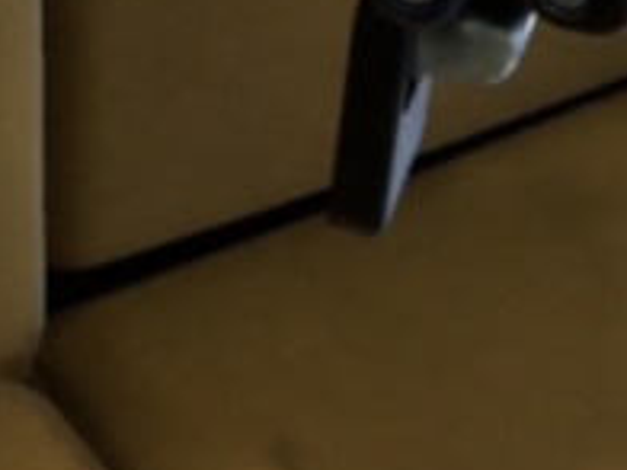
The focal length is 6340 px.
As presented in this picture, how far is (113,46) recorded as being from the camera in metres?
1.214

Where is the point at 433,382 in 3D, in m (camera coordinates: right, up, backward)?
(0.023, -0.029, -1.228)

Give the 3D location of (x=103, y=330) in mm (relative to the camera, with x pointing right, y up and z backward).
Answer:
(-42, -19, -1259)

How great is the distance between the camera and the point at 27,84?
3.958 feet

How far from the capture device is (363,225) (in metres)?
0.757

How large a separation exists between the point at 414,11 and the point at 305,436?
1.638ft

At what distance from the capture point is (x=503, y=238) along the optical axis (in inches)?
49.55

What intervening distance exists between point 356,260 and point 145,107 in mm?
59

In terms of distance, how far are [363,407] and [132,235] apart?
67 mm

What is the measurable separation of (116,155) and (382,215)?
0.486m

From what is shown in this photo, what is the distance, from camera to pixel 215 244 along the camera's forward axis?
4.415ft

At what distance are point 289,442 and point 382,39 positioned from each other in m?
0.490

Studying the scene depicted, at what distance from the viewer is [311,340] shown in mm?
1243

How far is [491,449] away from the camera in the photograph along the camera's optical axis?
1.211 m

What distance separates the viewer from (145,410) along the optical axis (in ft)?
4.057

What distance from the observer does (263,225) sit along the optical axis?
134.9 cm

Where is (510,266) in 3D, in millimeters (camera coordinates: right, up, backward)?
(39, -6, -1251)
